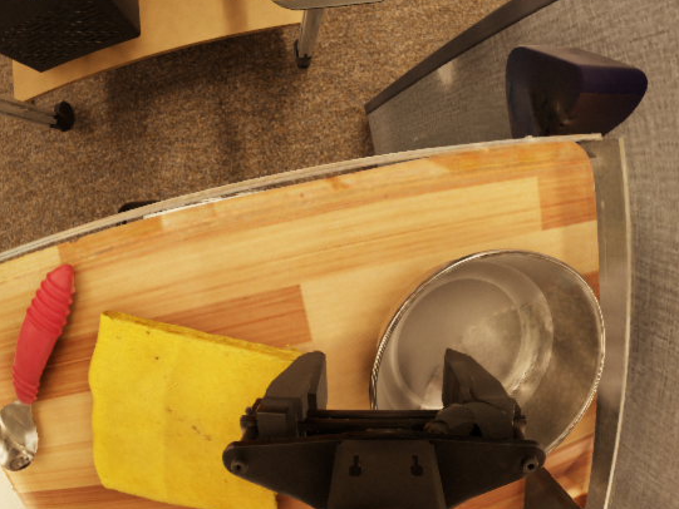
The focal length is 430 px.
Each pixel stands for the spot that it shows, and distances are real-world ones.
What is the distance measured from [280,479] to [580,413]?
0.511ft

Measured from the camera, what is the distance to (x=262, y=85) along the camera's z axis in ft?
2.24

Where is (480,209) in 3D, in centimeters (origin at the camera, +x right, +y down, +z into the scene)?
(7.1, -2.3, 20.9)

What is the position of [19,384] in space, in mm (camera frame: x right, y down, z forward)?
(-169, 62, 176)

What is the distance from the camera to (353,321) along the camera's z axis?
209 mm

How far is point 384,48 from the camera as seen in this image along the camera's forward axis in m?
0.70

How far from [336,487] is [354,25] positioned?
750mm

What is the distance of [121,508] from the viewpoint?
0.675 feet

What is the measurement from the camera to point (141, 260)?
0.625ft

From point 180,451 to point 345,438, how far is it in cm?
12.4

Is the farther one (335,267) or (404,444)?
(335,267)

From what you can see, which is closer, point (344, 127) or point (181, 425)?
point (181, 425)

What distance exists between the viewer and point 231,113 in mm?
683

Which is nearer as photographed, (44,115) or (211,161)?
(44,115)

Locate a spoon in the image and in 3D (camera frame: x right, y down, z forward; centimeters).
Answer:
(42, 322), at (-14.5, 2.9, 17.4)

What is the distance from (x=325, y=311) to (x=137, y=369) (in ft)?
0.31

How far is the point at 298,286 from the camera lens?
20.3 centimetres

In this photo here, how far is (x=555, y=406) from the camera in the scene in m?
0.20
